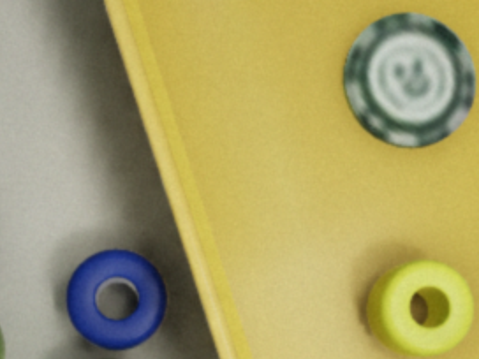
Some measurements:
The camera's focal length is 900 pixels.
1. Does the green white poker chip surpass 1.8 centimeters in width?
yes
